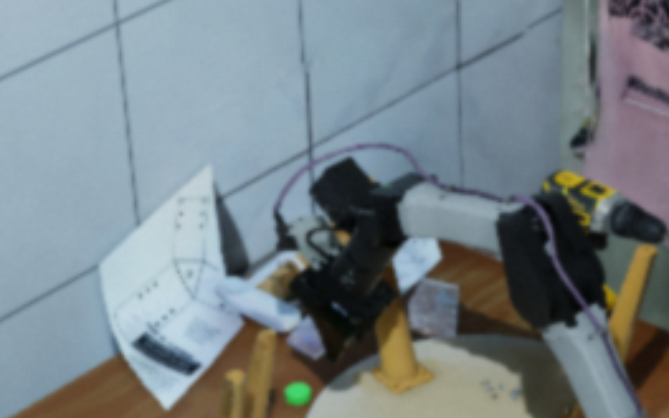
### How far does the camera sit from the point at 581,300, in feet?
8.8

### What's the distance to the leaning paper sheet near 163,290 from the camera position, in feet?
10.7

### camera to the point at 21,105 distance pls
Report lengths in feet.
9.9

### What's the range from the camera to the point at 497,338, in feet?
10.6

